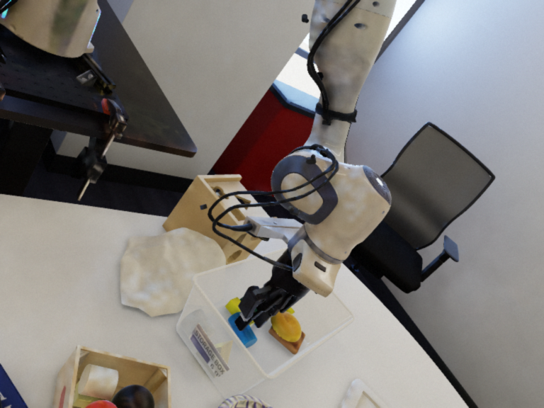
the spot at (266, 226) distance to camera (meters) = 0.785
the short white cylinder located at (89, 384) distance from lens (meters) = 0.592
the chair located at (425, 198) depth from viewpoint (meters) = 2.593
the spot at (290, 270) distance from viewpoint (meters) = 0.775
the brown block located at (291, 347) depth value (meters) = 0.940
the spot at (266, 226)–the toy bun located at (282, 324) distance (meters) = 0.254
